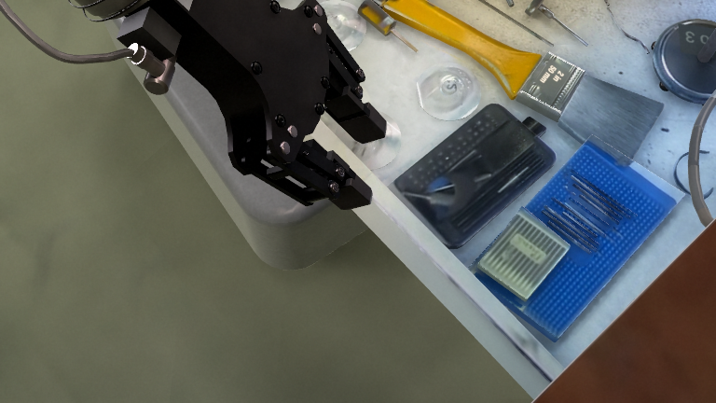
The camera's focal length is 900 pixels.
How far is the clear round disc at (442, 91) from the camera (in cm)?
67.8
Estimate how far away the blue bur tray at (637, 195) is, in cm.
62.1
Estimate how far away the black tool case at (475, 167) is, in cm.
67.3
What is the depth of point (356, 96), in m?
0.441
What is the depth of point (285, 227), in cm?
109.1
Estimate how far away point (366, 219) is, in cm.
67.0
